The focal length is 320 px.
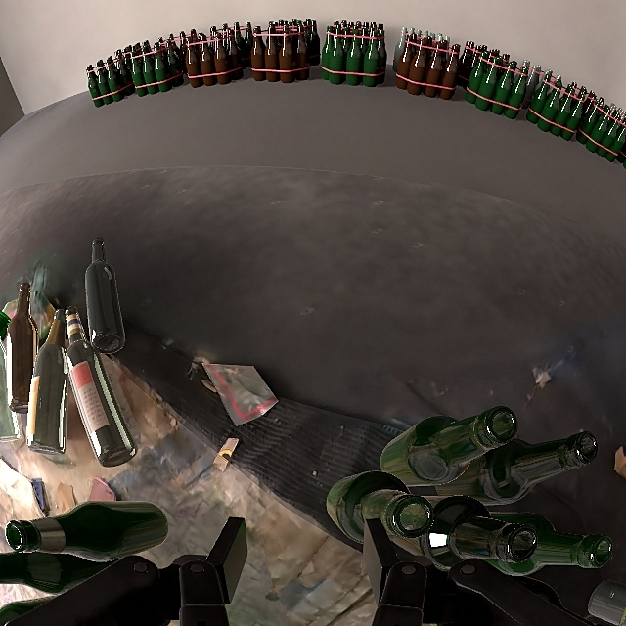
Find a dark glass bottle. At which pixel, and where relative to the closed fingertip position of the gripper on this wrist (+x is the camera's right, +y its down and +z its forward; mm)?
(101, 292), offset (-366, -134, 349)

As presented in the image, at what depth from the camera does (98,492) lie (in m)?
0.349

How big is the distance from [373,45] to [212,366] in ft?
4.297

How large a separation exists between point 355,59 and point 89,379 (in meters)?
1.377

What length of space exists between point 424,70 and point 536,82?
763mm

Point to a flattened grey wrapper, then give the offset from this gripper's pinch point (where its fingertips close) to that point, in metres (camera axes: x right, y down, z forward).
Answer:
[245,381], offset (-0.096, 0.002, 0.332)

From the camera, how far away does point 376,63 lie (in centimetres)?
99.5

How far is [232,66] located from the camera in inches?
43.86

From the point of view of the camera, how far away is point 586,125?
94.5 cm

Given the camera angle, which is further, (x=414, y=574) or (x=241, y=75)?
(x=241, y=75)

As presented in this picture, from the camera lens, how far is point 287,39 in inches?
37.24

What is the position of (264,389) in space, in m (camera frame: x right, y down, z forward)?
(-0.070, 0.111, 0.445)

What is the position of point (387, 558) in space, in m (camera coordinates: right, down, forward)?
(0.026, 0.084, 0.084)

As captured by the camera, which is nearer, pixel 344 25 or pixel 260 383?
pixel 260 383

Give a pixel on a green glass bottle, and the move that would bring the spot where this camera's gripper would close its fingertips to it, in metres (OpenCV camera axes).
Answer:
[422,447], offset (0.101, 0.022, 0.138)

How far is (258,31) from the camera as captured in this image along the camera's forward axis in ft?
3.121

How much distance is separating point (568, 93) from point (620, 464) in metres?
1.461

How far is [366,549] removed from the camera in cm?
10.6

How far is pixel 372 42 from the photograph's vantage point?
927 millimetres

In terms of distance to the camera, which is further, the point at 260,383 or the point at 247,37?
the point at 247,37
